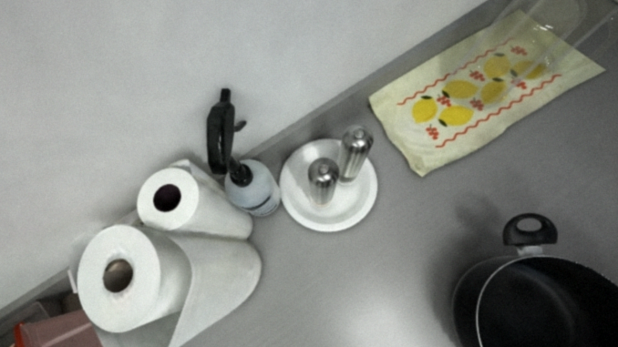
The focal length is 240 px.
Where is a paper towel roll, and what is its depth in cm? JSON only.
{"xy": [126, 275], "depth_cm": 33.9}
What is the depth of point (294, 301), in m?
0.52
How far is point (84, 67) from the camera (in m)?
0.23
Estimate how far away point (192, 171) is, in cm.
33.7
